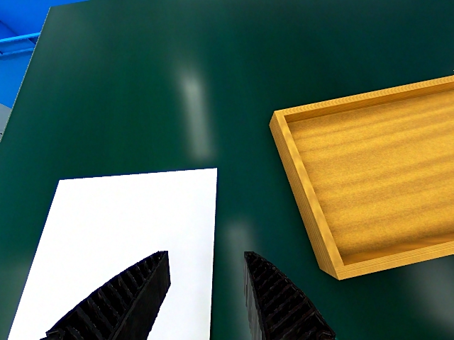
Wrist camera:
The side offset from the fingertips to the wooden tray at 443,248 works out to 7.1 inches to the right.
The side offset from the fingertips to the point at 104,260 works out to 4.2 inches to the left.
The side offset from the fingertips to the point at 445,159 works out to 9.6 inches to the right.
From the wrist cam's viewpoint, getting the tool on the point at 445,159 means going up.
The axial distance from the jaws to the wooden tray at 443,248 is 0.7 inches.
Only counting the approach direction, the point at 104,260 is forward of the fingertip plane by 1.6 inches.
Before approaching the point at 203,328, the arm must first move 0.2 inches to the left and 2.9 inches down.
The approach depth from the fingertips to the point at 203,328 is about 0.5 inches.
